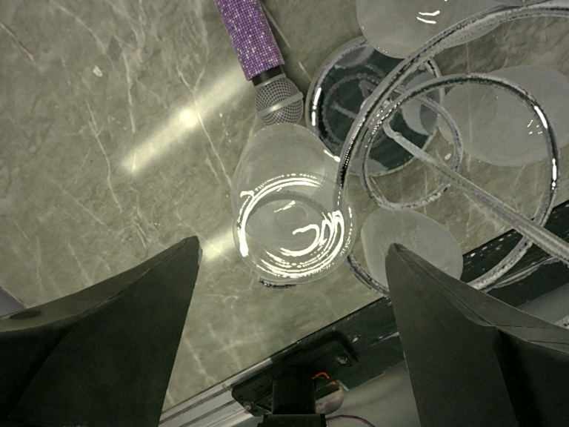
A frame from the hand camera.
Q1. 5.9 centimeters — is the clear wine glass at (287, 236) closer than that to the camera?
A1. nope

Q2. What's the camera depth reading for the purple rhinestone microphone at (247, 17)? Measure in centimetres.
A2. about 28.2 centimeters

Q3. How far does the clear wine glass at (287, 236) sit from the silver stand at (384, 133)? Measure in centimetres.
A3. about 24.1 centimeters

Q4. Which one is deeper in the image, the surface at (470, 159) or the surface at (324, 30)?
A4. the surface at (470, 159)

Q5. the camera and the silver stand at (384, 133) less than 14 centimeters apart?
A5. nope

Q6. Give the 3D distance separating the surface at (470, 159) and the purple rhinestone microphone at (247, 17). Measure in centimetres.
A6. about 28.7 centimeters

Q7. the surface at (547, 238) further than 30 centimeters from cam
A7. nope

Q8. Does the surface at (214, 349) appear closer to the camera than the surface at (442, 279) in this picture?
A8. nope

